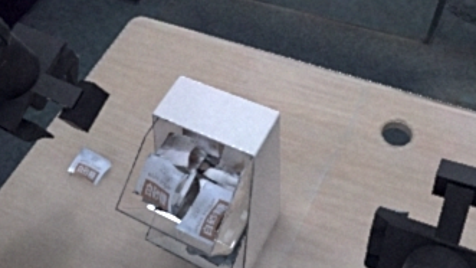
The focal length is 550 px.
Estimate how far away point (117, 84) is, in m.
1.011
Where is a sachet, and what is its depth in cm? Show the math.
Position in the image: (158, 180)
Opposite edges: (151, 201), (169, 161)
Apparent size = √((169 − 151)² + (201 − 161)²) = 44 px
True size ≈ 5.1 cm
Distance = focal length × true size / apparent size = 550 × 5.1 / 44 = 63.8 cm
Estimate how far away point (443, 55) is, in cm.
186.6
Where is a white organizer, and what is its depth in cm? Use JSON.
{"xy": [230, 117], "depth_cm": 62.9}
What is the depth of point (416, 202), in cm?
80.4
